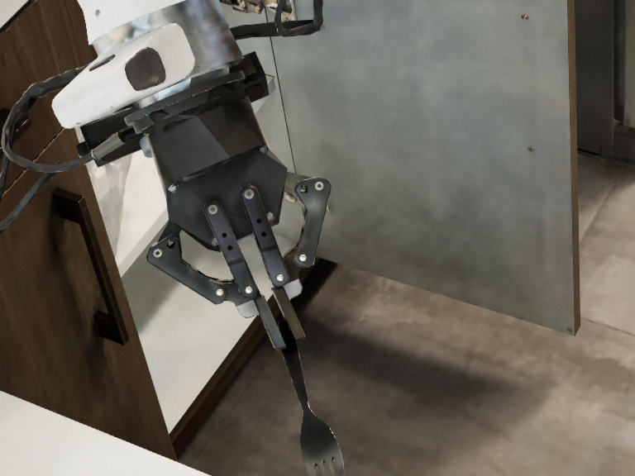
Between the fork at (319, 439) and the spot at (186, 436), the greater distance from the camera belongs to the spot at (186, 436).
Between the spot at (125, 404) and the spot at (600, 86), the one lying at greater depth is the spot at (600, 86).
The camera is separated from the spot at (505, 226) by 2.03m.
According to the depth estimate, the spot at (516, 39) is 1.80m from the camera.
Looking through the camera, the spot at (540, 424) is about 2.15m away.
